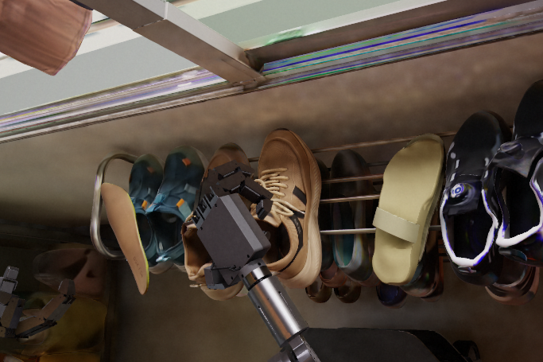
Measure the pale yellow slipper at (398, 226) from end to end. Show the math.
Physical size ≈ 24.0 cm
Edges: (384, 283), (420, 139)
Apparent size = √((420 - 384)² + (283 - 139)²) = 148 px
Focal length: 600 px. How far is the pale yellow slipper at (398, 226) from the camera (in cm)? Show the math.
Depth = focal length · physical size / apparent size = 600 · 24.0 / 148 = 97.3 cm
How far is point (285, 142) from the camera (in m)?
1.095
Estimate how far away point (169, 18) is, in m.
0.783
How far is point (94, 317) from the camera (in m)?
2.217
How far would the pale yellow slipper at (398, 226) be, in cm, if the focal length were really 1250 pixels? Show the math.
Depth = focal length · physical size / apparent size = 1250 · 24.0 / 148 = 202.7 cm
